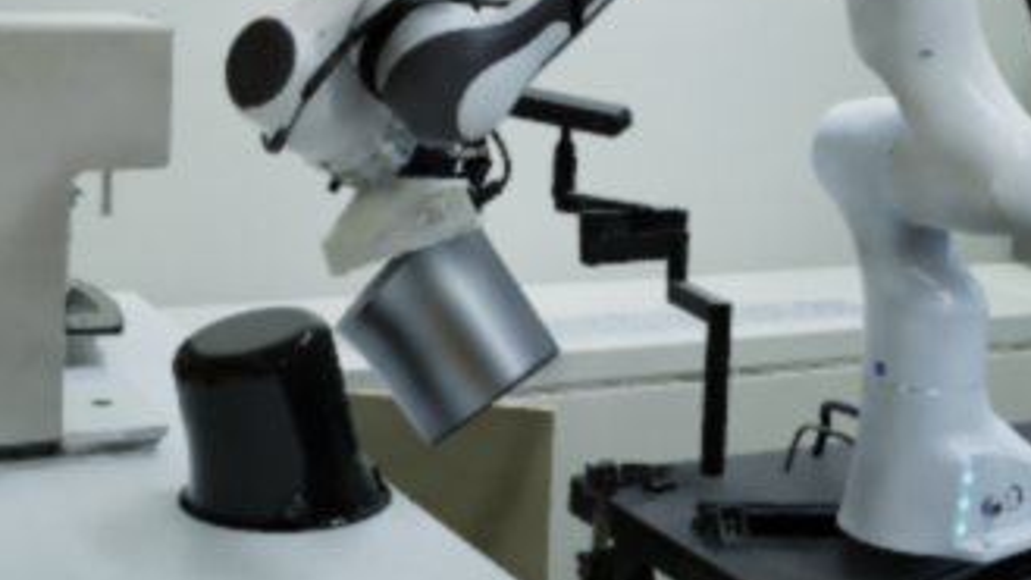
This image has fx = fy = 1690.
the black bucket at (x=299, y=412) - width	0.4 ft.
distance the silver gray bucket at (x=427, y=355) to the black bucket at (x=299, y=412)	0.5 ft.
